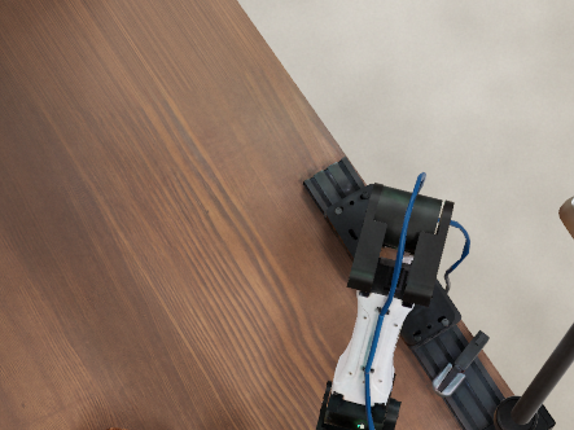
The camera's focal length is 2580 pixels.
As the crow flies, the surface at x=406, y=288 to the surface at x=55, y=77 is 70 centimetres.
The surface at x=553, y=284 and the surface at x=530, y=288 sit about 4 centimetres from each other.
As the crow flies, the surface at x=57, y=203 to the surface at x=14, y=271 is 10 centimetres.
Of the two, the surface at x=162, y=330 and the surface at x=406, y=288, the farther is the surface at x=162, y=330.
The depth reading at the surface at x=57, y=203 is 318 centimetres.
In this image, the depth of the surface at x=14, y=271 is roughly 315 centimetres.
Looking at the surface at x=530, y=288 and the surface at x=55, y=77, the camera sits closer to the surface at x=55, y=77.
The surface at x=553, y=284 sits 395 centimetres from the camera.
